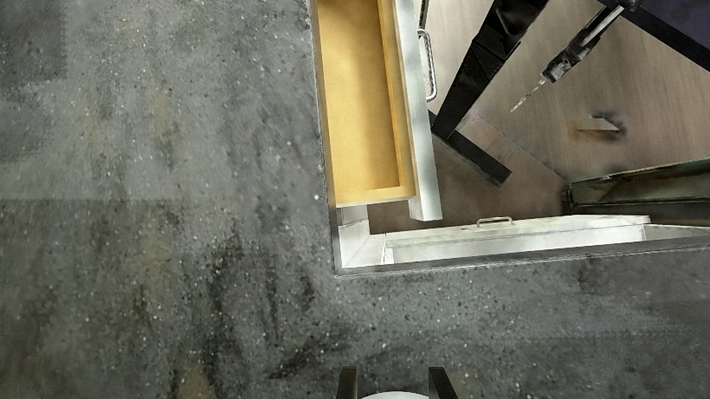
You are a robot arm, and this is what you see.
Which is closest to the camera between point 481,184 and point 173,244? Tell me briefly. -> Point 173,244 is nearer.
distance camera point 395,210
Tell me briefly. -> That's 107.2 centimetres.
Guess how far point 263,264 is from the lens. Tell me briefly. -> 23.4 centimetres.
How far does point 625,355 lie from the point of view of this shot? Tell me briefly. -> Roughly 19.0 centimetres.
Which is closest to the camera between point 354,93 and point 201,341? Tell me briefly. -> I'd say point 201,341.
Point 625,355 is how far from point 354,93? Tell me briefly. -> I'd say 41.2 centimetres.
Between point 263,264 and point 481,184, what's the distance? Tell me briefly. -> Roughly 100.7 centimetres in a straight line.
